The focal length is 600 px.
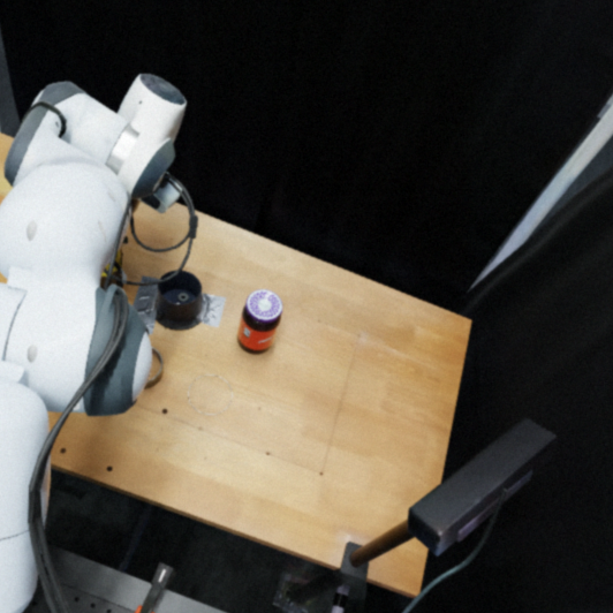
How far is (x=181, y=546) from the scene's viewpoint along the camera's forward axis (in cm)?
173.6

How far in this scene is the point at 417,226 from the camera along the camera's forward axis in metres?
1.535

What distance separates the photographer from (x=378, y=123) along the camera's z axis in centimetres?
132.1

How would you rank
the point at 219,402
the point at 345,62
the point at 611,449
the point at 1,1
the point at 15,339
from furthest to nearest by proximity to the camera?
the point at 1,1 > the point at 345,62 > the point at 219,402 > the point at 611,449 > the point at 15,339

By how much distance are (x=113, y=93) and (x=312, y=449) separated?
3.266 feet

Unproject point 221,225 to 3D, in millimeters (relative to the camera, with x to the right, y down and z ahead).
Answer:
(-179, -171, 1300)

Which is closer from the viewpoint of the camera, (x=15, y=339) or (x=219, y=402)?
(x=15, y=339)

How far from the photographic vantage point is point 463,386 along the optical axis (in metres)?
1.318

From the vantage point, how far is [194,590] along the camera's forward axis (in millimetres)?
1680

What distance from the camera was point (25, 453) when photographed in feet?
1.509

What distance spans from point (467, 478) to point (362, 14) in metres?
0.920

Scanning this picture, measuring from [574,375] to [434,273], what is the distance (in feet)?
2.345

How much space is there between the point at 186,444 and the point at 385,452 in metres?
0.365

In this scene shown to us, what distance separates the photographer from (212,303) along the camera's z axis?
119.3 centimetres

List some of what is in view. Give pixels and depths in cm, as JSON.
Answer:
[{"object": "black cylindrical holder", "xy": [190, 285], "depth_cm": 117.1}, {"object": "dark jar", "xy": [247, 337], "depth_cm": 110.0}]

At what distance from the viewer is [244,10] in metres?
1.167

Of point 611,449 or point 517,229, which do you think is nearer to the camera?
point 611,449

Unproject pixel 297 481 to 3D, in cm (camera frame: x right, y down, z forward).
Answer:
(-1.5, 30.9, 103.8)
